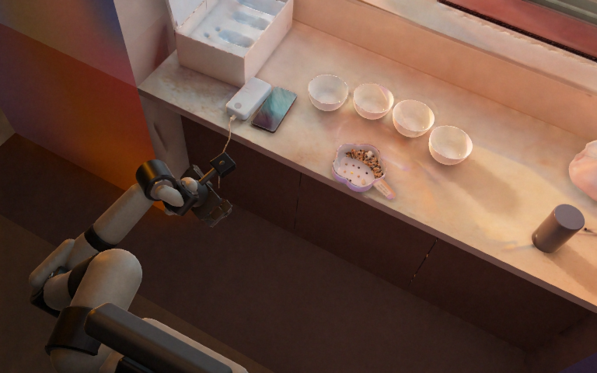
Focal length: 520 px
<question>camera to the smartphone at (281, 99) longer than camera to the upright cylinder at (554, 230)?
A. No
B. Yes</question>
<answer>B</answer>
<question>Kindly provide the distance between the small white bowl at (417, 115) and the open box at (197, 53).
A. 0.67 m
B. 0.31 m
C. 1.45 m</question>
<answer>A</answer>
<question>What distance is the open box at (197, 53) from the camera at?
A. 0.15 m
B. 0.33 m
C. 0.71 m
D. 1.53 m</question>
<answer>D</answer>
